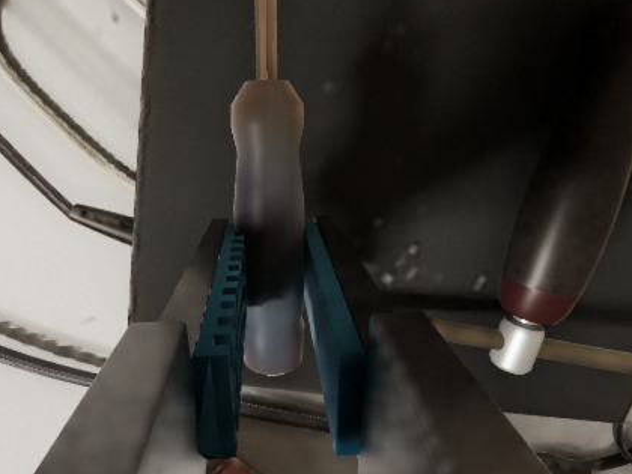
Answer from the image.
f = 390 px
how far from the black handled screwdriver at (629, 36) are the gripper tips right now
92mm

